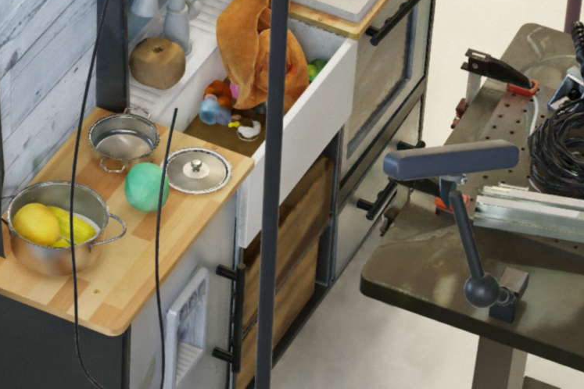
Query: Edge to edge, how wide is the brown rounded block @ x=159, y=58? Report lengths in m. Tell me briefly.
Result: Best guess: 0.08 m.
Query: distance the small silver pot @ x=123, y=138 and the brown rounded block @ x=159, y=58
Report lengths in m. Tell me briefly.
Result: Estimated: 0.13 m.
